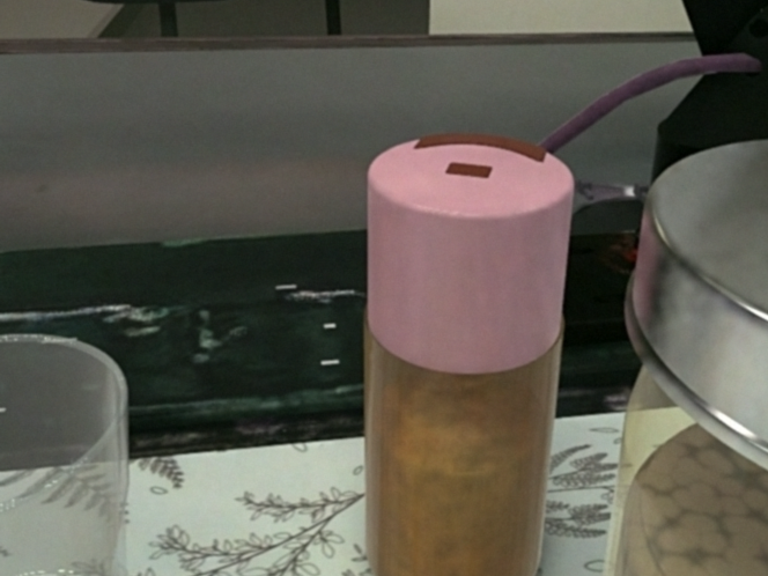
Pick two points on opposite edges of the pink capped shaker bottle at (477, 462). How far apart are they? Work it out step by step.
True span ≈ 4.5 cm
Opposite edges: (364, 458), (549, 466)
Apparent span = √((549 − 364)² + (466 − 458)²) = 185 px
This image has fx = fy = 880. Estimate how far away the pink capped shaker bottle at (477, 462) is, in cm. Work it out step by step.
Distance from the camera = focal length × true span ÷ apparent span = 880 × 4.5 ÷ 185 = 21.4 cm
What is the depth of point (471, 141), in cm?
20.9
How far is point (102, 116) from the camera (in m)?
0.563
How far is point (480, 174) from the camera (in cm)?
19.0
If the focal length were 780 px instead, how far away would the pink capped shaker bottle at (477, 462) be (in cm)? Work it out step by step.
Distance from the camera = focal length × true span ÷ apparent span = 780 × 4.5 ÷ 185 = 19.0 cm
